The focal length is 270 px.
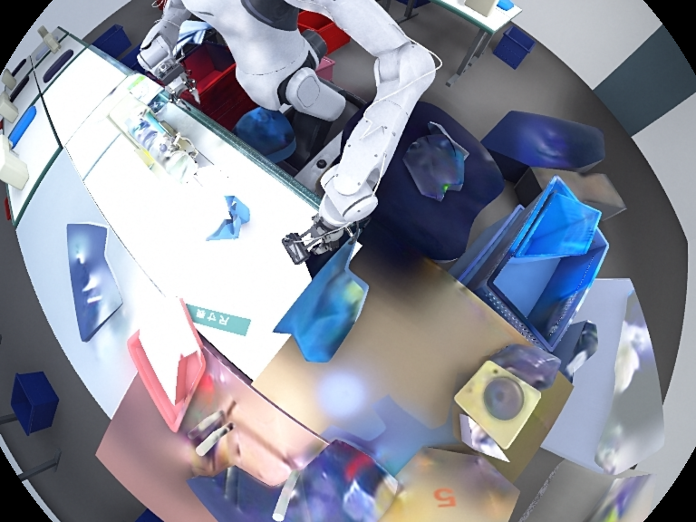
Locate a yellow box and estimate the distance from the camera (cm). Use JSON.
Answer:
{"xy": [479, 399], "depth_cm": 61.9}

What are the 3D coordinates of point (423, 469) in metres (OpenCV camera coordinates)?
(0.231, 0.637, 0.635)

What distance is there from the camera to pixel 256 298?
28.47 inches

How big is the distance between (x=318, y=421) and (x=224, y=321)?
39.1 centimetres

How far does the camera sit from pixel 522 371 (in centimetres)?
66.0

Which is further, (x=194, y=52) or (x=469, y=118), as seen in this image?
(x=469, y=118)

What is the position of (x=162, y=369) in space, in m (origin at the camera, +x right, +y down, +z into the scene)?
(-0.513, 0.300, 0.589)

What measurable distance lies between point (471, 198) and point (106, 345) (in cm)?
141.2

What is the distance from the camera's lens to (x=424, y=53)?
434 mm

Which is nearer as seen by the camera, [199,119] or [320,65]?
[199,119]

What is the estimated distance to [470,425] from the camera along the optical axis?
606mm

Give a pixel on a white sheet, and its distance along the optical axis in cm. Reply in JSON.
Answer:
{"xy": [177, 337], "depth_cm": 62.4}

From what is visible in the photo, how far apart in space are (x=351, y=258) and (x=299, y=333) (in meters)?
0.26

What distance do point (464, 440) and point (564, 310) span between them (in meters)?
0.69

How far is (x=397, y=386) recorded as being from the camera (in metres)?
0.71

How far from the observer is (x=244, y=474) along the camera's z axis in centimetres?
60.6

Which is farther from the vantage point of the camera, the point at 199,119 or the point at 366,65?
the point at 366,65

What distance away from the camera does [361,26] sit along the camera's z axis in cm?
37.8

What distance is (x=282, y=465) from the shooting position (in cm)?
63.5

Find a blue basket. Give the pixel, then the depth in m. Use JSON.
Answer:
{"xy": [565, 223], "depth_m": 0.974}

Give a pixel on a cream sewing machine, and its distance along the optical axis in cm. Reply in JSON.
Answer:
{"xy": [122, 114], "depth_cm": 55.2}
